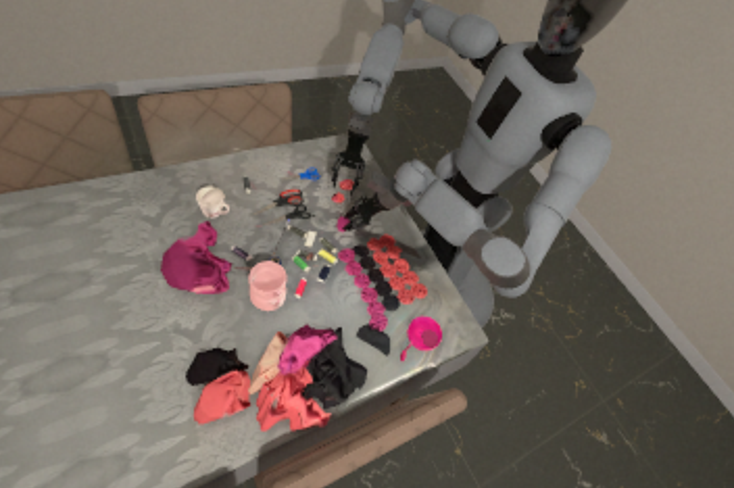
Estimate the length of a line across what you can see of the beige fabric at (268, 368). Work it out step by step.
Real size ≈ 14.5 cm
Edges: (257, 391), (285, 335)
Size in pixels = √((285 − 257)² + (391 − 335)²) = 63 px
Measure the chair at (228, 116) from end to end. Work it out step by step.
Real size ≈ 43.9 cm
Edges: (146, 132), (291, 105)
Size in pixels = √((291 − 146)² + (132 − 105)²) = 147 px
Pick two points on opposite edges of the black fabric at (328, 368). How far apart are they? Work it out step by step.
Real size ≈ 12.8 cm
Edges: (314, 356), (354, 390)
Size in pixels = √((354 − 314)² + (390 − 356)²) = 52 px
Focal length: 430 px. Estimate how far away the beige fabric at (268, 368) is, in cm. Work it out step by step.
Distance from the camera = focal length × real size / size in pixels = 430 × 14.5 / 63 = 99.0 cm
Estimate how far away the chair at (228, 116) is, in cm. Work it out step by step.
Distance from the camera = focal length × real size / size in pixels = 430 × 43.9 / 147 = 128.4 cm
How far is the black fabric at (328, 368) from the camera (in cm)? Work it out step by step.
Distance from the camera = focal length × real size / size in pixels = 430 × 12.8 / 52 = 105.8 cm
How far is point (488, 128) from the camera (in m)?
1.123
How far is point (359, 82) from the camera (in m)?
1.276
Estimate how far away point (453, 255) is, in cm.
158.3
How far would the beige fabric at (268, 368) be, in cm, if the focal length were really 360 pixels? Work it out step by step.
Distance from the camera = focal length × real size / size in pixels = 360 × 14.5 / 63 = 82.9 cm
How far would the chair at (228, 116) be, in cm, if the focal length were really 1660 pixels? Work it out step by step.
Distance from the camera = focal length × real size / size in pixels = 1660 × 43.9 / 147 = 495.7 cm
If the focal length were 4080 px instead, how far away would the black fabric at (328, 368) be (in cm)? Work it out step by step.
Distance from the camera = focal length × real size / size in pixels = 4080 × 12.8 / 52 = 1004.3 cm
